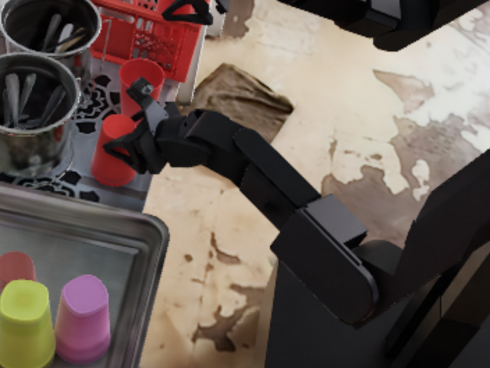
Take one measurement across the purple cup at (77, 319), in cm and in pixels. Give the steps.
True size ≈ 7.1 cm
Endpoints: (56, 319), (108, 319)
Size in pixels = 108 - 56 = 52 px
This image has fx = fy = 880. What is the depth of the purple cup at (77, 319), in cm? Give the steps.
Distance = focal length × true size / size in pixels = 880 × 7.1 / 52 = 120.2 cm
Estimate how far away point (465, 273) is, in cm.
155.2
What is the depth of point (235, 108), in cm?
262.1
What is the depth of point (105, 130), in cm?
134.9
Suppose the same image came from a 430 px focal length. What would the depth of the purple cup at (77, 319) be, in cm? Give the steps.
Distance = focal length × true size / size in pixels = 430 × 7.1 / 52 = 58.7 cm
